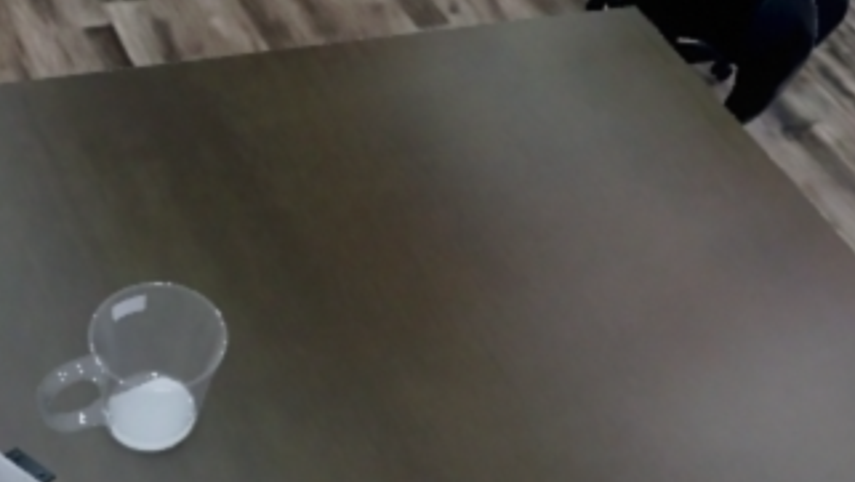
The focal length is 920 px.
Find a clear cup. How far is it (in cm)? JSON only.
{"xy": [145, 366], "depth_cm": 66.7}
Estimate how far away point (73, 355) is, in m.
0.672
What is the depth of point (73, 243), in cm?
72.9
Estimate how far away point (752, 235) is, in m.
1.022
